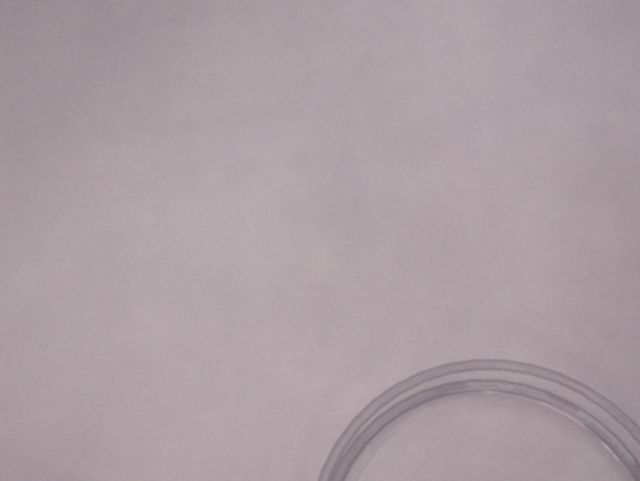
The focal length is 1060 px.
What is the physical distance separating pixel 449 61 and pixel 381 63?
20 mm

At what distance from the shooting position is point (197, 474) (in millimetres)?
256

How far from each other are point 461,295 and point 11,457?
0.120m

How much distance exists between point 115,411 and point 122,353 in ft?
0.050

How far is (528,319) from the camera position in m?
0.273

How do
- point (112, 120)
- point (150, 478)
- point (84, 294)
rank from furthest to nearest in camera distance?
point (112, 120)
point (84, 294)
point (150, 478)

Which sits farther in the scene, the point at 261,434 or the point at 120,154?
the point at 120,154

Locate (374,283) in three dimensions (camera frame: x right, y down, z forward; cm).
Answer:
(1.4, 1.1, 27.8)

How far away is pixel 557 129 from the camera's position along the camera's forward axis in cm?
29.8

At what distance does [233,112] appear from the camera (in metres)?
0.301

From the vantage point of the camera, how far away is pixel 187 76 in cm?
30.6

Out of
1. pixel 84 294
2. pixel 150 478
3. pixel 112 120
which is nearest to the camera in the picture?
pixel 150 478

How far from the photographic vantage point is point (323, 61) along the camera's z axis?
308 millimetres

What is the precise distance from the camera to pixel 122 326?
0.273 metres

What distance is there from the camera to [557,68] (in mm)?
306

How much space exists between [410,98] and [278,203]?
5.0 cm

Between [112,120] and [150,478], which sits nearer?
[150,478]

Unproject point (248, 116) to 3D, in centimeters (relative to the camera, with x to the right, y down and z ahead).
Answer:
(-2.0, -3.5, 30.0)

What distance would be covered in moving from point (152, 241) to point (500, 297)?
9.3 cm

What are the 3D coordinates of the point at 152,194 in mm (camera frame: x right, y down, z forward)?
(-46, -13, 289)

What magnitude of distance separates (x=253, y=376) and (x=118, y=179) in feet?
0.226

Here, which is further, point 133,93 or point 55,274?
point 133,93

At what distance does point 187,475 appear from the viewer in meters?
0.256
